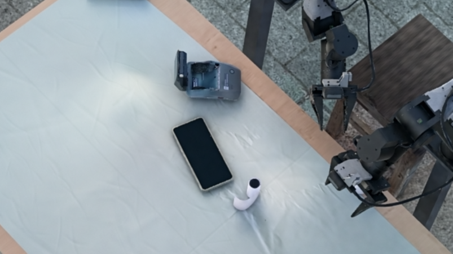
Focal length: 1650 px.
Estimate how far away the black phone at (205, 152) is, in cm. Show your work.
True span ≈ 8.1 cm
Opposite edges: (186, 162), (218, 146)
Span in the image = √((218 - 186)² + (162 - 146)²) = 36 px
Depth = focal length · true span / span in the image = 1650 · 8.1 / 36 = 371.2 cm
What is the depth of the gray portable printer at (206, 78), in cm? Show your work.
True span ≈ 9.1 cm
Opposite edges: (201, 98), (212, 60)
Span in the image = √((212 - 201)² + (98 - 60)²) = 40 px
Depth = focal length · true span / span in the image = 1650 · 9.1 / 40 = 375.4 cm
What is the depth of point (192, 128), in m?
3.74
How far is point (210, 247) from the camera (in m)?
3.62
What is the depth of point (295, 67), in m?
4.41
